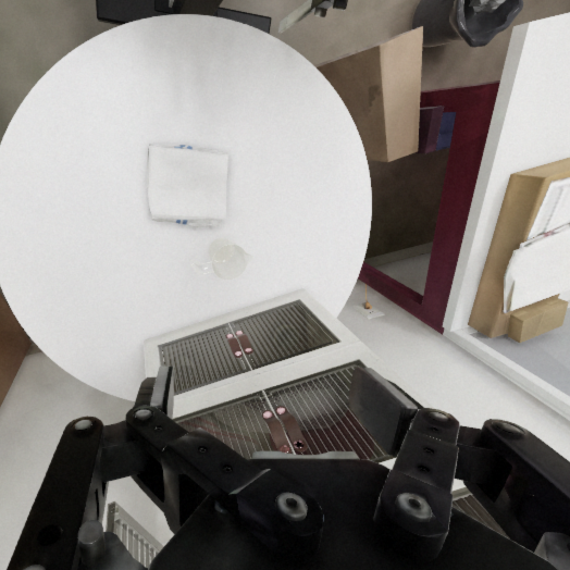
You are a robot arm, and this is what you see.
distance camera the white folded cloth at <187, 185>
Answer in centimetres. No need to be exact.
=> 69 centimetres
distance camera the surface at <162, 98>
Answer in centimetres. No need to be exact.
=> 64 centimetres
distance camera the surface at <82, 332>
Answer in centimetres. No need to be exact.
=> 70 centimetres
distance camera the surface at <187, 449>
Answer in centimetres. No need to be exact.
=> 7 centimetres
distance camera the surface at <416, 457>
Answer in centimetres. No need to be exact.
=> 9 centimetres
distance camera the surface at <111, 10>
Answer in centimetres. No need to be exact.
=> 104 centimetres
